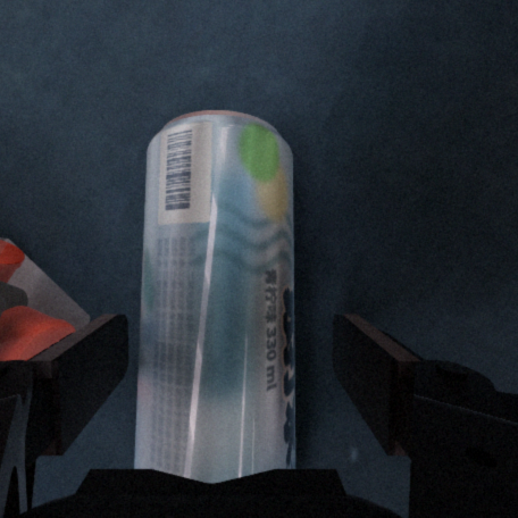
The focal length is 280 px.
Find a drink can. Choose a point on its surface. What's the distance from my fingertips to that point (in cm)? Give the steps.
Where the fingertips would meet: at (230, 339), depth ≈ 10.1 cm
Drink can: at (209, 283), depth ≈ 8.0 cm
Ahead = object depth - fingertip depth = 8.0 - 10.1 = -2.1 cm
Right of the fingertips ≈ -0.5 cm
Down from the fingertips ≈ -2.3 cm
Straight-line distance = √(ahead² + right² + down²) = √((-2.1)² + (-0.5)² + (-2.3)²) = 3.2 cm
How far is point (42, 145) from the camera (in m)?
0.169
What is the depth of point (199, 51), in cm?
15.2
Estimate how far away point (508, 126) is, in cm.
11.7
